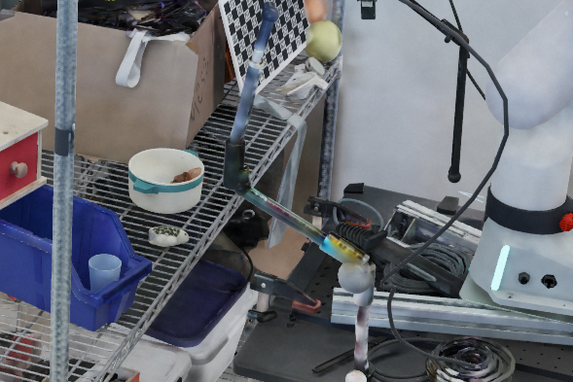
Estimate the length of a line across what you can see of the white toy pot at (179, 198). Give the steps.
Real size ≈ 12.1 cm
Edge pixels: (128, 181), (202, 181)
Apparent size = 202 - 128 = 74 px
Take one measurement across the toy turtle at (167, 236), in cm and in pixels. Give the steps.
Real size ≈ 6.4 cm
Edge pixels: (148, 236), (188, 236)
Apparent size = 188 - 148 = 40 px
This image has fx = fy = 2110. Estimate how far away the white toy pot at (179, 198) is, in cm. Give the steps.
Distance from the camera = focal length * real size / apparent size = 2110 * 12.1 / 74 = 345.0 cm
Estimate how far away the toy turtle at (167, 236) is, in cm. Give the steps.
Distance from the camera = focal length * real size / apparent size = 2110 * 6.4 / 40 = 337.6 cm
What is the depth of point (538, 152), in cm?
300.8
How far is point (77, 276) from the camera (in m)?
3.09
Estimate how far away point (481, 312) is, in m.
3.08
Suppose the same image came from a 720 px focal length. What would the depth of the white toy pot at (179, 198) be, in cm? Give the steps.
Distance from the camera = focal length * real size / apparent size = 720 * 12.1 / 74 = 117.7 cm
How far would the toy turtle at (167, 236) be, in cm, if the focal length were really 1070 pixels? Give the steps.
Distance from the camera = focal length * real size / apparent size = 1070 * 6.4 / 40 = 171.2 cm
